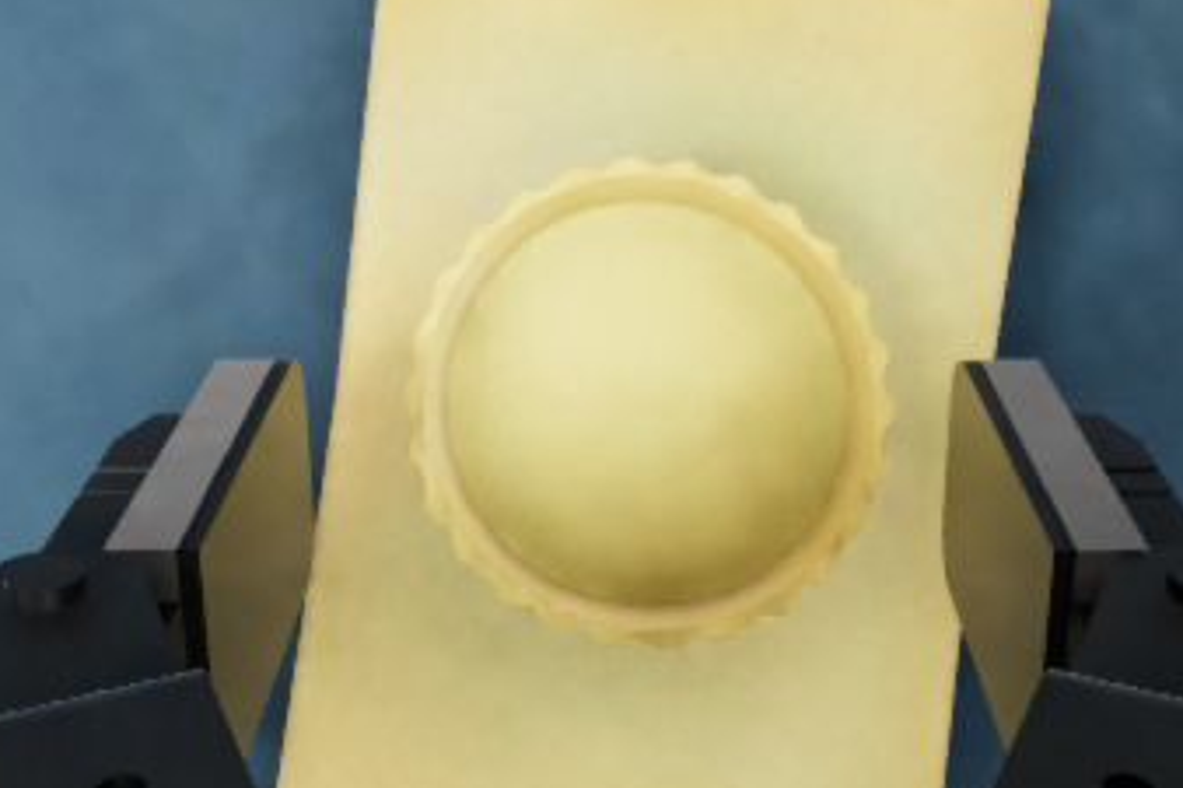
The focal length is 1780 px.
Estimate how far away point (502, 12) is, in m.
0.19
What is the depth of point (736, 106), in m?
0.19
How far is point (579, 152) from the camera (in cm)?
18.6
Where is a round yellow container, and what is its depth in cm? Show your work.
Position in the image: (621, 386)
Opposite edges: (403, 389), (892, 419)
Size in the image = √((892 - 403)² + (419 - 389)²) = 490 px
Physical size ≈ 4.7 cm
Distance = focal length × physical size / size in the image = 1780 × 4.7 / 490 = 17.1 cm
